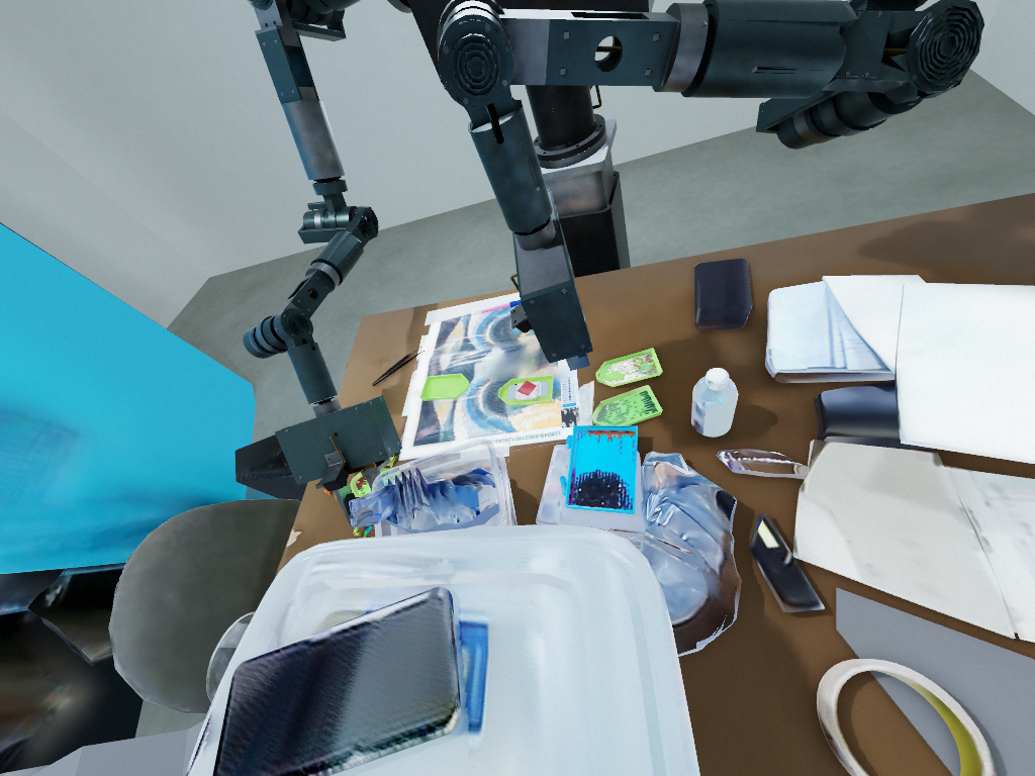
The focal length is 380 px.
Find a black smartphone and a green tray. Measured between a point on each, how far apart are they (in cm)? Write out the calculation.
Black smartphone: at (296, 710), depth ≈ 26.1 cm
Green tray: at (620, 413), depth ≈ 52.8 cm
Gap across the image ≈ 35.2 cm
Depth gap = 52.8 - 26.1 = 26.7 cm
Straight-line distance = √(gap across the image² + depth gap²) = √(35.2² + 26.7²) = 44.2 cm
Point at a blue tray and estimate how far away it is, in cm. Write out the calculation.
Position in the image: (593, 461)
Opposite edges: (597, 511), (599, 425)
Apparent size = √((599 - 597)² + (511 - 425)²) = 86 px
Actual size ≈ 11.2 cm
Depth = focal length · actual size / apparent size = 380 · 11.2 / 86 = 49.5 cm
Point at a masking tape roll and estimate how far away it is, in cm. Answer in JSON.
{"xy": [829, 721], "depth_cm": 29.6}
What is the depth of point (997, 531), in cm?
33.1
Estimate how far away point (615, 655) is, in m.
0.221
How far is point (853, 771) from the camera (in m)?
0.279
